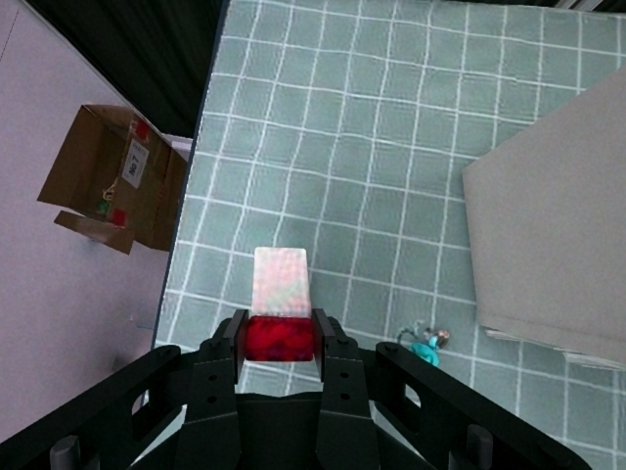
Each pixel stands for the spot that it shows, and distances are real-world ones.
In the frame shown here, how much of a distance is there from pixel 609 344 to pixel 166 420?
0.703 feet

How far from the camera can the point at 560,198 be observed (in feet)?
0.557

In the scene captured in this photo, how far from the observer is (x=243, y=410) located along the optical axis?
0.066 meters

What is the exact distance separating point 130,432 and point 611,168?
241 mm

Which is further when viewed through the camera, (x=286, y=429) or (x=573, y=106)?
(x=573, y=106)

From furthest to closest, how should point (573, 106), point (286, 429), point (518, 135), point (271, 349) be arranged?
point (518, 135), point (573, 106), point (271, 349), point (286, 429)

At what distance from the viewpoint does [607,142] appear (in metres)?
0.147

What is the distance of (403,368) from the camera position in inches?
3.53

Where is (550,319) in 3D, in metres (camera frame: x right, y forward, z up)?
(0.150, 0.177, -0.055)

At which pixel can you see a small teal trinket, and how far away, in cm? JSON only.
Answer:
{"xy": [423, 349], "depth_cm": 21.4}

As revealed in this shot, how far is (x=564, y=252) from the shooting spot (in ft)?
0.550

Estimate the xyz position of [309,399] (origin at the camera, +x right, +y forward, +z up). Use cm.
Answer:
(-0.2, 7.4, -4.9)

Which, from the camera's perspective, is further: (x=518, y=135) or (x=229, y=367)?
(x=518, y=135)

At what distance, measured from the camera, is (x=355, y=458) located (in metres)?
0.047

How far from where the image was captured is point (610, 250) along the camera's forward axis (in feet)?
0.478

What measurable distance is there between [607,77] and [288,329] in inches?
8.51

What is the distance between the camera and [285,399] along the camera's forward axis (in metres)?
0.073

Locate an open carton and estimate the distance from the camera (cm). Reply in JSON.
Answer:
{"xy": [145, 195], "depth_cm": 69.0}

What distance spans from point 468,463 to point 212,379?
0.069 meters
